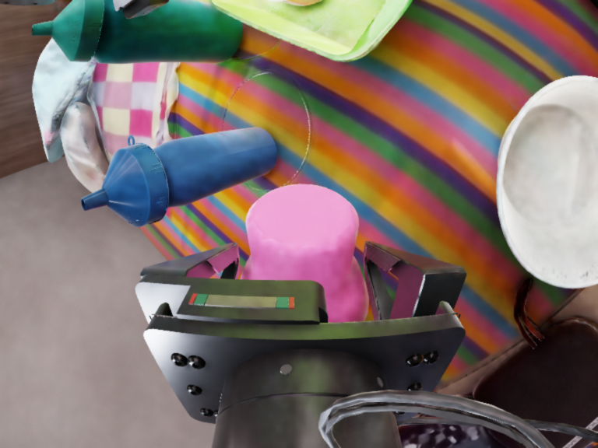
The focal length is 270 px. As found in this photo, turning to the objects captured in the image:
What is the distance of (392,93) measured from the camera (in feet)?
0.882

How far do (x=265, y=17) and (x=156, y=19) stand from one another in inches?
5.16

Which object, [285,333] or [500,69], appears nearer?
[285,333]

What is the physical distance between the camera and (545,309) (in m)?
0.240

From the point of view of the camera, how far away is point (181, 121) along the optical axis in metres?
0.470

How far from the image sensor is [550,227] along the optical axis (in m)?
0.206

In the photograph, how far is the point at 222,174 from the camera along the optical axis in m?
0.296

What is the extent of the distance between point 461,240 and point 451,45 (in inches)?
8.76

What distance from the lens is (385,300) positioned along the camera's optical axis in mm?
145

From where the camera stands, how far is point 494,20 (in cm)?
17.3

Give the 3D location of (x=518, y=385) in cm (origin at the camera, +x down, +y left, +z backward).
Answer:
(23.0, -31.3, -24.9)

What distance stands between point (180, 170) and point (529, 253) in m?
0.332

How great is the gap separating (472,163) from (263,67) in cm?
29.8

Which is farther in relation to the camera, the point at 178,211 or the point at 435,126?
the point at 178,211

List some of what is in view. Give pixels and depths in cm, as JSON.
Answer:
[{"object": "teal funnel", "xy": [82, 26], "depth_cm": 15.4}, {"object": "greyish-beige cloth", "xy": [80, 155], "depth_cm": 50.5}, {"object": "blue bottle", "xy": [233, 166], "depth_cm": 30.8}, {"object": "blue funnel", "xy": [142, 191], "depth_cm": 21.5}]

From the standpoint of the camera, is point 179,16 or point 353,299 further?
point 179,16

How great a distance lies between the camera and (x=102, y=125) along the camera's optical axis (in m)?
0.519

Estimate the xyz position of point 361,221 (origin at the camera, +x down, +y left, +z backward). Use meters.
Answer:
(-0.004, -0.082, -0.349)
